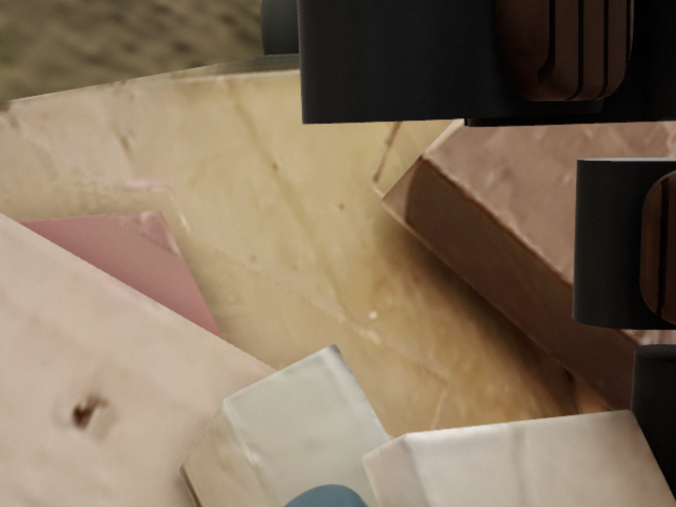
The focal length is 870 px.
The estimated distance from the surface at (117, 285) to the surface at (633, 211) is 5 inches.
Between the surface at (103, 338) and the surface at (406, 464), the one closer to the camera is the surface at (406, 464).
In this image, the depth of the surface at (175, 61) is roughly 51 inches.
